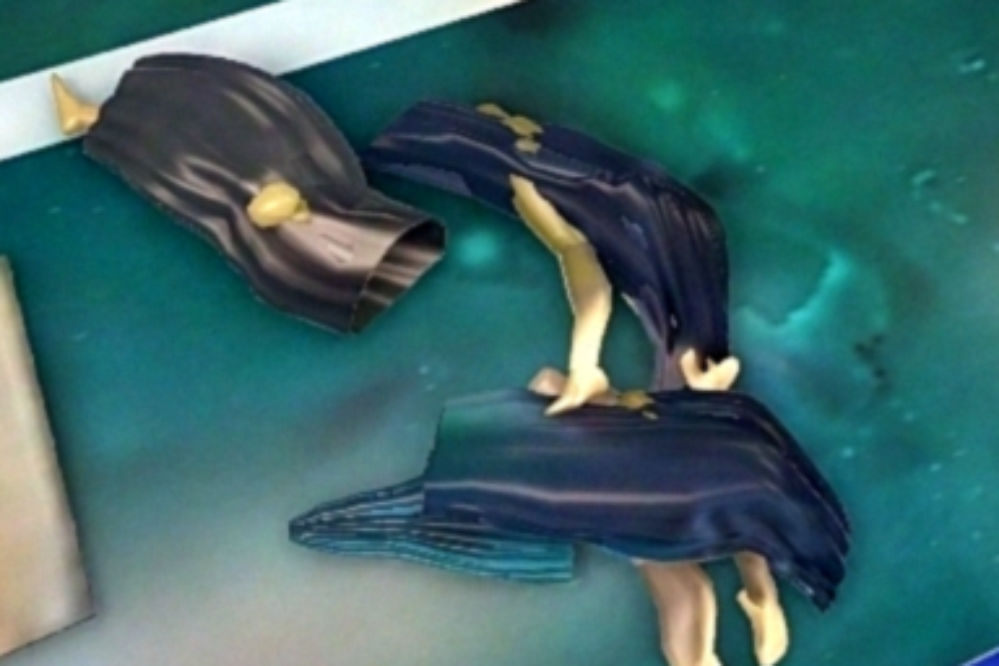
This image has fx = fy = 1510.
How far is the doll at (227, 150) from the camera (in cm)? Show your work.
True size ~ 17.1 cm
Edges: (130, 69), (400, 295)
Size in pixels = sqrt((400 - 130)**2 + (295 - 69)**2) = 352 px
Depth = focal length * true size / size in pixels = 1510 * 17.1 / 352 = 73.4 cm
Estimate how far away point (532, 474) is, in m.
0.679
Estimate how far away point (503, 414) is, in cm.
69.6
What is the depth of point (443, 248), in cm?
74.8
